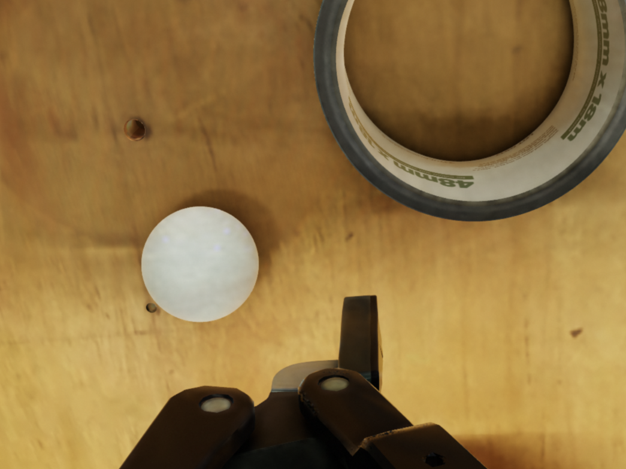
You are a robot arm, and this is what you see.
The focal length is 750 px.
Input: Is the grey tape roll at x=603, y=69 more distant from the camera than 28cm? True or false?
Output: false
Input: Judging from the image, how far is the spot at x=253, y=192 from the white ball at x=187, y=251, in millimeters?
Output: Straight line: 41mm.
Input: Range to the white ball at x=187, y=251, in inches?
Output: The depth is 9.5in.
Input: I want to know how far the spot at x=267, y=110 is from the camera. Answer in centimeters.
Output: The depth is 26.0cm.
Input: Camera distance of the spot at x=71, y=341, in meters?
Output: Maybe 0.297m.
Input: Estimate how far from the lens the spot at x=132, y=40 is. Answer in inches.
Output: It's 10.1in away.
